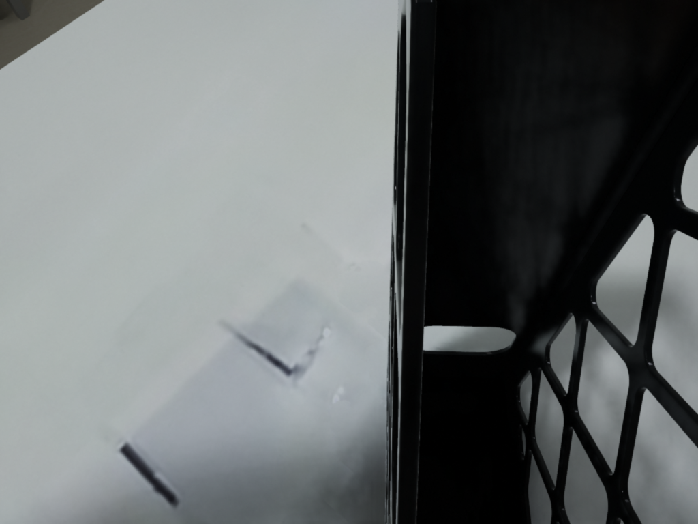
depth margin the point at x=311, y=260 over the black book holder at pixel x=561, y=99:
243 millimetres
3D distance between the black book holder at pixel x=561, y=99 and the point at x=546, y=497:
241 millimetres
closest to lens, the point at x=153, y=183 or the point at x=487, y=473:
The point at x=487, y=473
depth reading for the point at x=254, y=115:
455 millimetres
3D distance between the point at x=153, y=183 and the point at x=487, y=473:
312 millimetres
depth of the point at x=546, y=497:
302 millimetres
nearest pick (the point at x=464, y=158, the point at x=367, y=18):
The point at x=464, y=158
